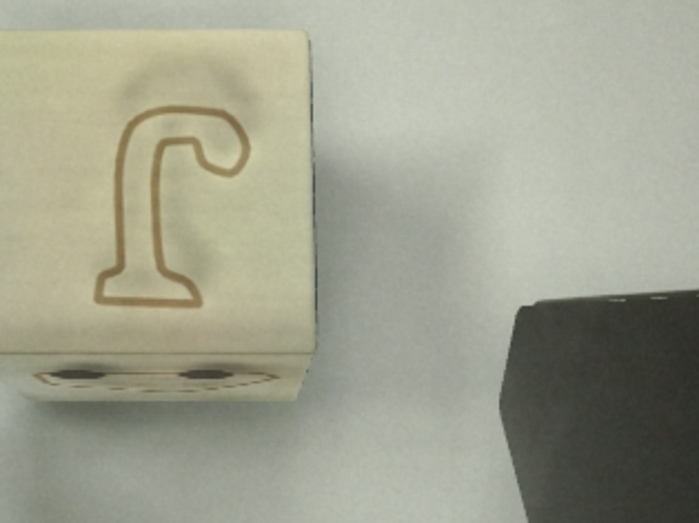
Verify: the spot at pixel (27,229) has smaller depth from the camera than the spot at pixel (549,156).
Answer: yes
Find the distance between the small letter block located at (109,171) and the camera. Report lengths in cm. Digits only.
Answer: 8.9
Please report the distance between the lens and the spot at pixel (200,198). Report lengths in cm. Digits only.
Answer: 8.9
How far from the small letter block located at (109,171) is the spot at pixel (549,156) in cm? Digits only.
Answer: 5.7
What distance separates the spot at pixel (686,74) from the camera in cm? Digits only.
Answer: 13.0
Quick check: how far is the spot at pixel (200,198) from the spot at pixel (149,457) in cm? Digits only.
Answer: 3.6
